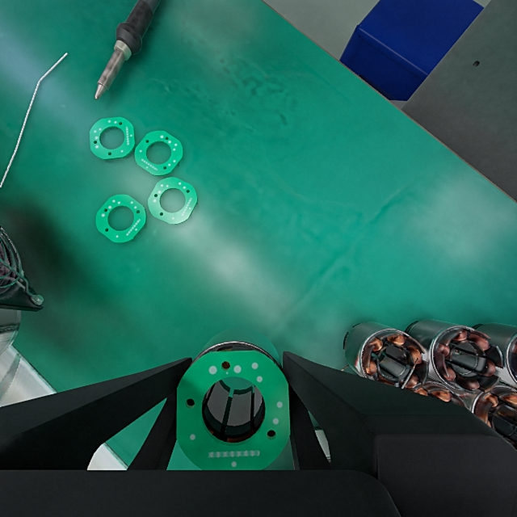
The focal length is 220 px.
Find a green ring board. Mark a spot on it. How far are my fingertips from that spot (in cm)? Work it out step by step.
Where the fingertips would meet: pixel (237, 367), depth ≈ 10.3 cm
Green ring board: pixel (99, 219), depth ≈ 19.2 cm
Forward = object depth - fingertip depth = 19.2 - 10.3 = 8.9 cm
Right of the fingertips ≈ -13.1 cm
Down from the fingertips ≈ -8.7 cm
Straight-line distance = √(forward² + right² + down²) = √(8.9² + (-13.1)² + (-8.7)²) = 18.1 cm
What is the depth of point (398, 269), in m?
0.19
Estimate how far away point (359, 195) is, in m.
0.20
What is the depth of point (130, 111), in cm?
20.7
